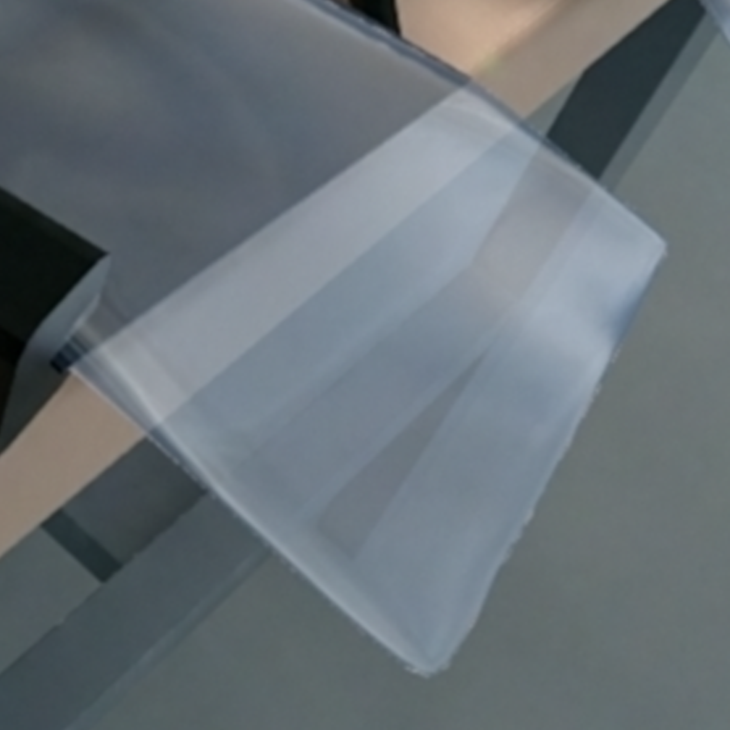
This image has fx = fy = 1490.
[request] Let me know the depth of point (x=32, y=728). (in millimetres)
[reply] Roughly 657 millimeters.
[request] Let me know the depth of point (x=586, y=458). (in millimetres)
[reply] Roughly 1295 millimeters.
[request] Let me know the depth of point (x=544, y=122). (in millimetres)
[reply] Roughly 1550 millimeters.
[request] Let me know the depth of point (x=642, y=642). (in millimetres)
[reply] Roughly 1199 millimeters.
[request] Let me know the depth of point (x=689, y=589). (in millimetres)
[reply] Roughly 1246 millimeters.
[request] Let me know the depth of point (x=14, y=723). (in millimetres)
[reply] Roughly 655 millimeters.
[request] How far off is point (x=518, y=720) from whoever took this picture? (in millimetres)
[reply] The camera is 1121 millimeters from point (x=518, y=720).
